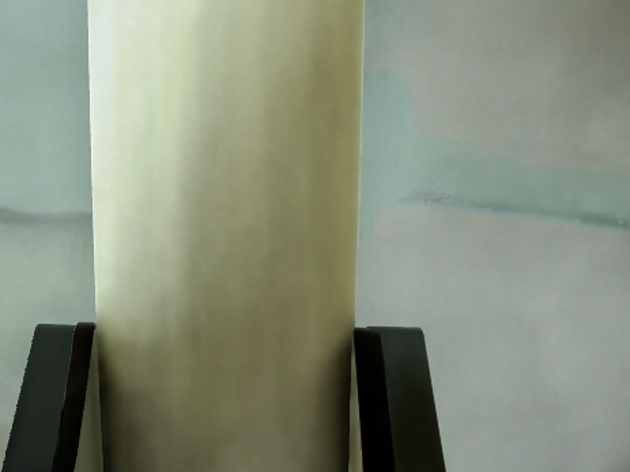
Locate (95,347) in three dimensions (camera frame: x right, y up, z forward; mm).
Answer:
(-24, -12, 115)

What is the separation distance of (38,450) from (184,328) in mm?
19

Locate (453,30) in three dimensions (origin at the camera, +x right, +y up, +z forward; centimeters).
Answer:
(2.1, 3.1, 15.7)

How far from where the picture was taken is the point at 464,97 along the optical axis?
0.527ft

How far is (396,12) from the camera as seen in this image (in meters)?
0.155

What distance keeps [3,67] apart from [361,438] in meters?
0.081

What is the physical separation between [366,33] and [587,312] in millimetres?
62

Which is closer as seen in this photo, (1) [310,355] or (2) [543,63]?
(1) [310,355]

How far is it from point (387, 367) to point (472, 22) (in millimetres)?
66

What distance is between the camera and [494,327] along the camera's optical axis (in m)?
0.176

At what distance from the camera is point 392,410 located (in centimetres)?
10.8

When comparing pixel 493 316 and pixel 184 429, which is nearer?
pixel 184 429

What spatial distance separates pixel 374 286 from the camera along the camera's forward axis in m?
0.171

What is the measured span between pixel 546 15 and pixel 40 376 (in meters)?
0.093

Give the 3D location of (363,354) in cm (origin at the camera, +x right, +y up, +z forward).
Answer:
(0.5, -1.3, 11.3)

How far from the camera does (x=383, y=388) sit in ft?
0.359

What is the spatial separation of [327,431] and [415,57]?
6.5 centimetres

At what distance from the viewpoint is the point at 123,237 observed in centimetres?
10.5

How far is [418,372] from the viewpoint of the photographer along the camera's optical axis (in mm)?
112

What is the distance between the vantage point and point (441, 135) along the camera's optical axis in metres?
0.163

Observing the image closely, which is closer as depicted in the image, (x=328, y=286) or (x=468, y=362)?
(x=328, y=286)
